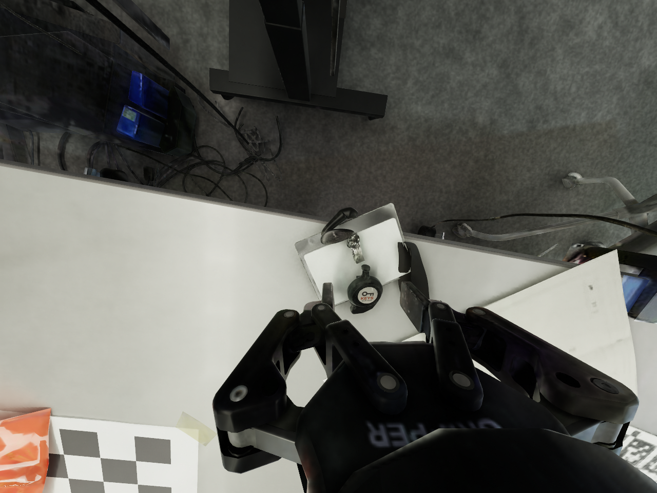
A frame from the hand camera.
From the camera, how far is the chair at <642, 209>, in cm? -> 54.6 centimeters
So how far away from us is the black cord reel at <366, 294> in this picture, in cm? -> 16.5 centimeters
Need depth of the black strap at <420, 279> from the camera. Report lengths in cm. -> 18.1 centimeters
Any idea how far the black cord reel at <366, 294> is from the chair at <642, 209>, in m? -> 0.921 meters
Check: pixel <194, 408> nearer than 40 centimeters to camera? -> yes
